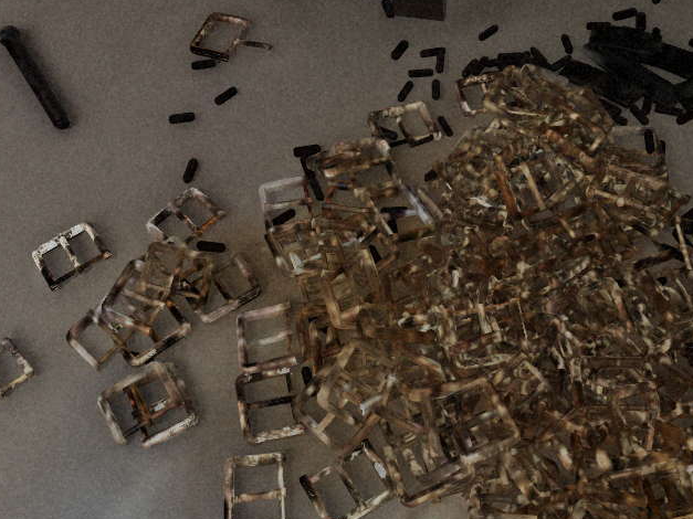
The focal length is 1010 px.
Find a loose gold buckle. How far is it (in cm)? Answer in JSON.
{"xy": [203, 29], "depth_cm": 42.5}
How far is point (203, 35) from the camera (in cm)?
42.5
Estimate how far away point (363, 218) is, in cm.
35.2
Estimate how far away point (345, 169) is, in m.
0.354
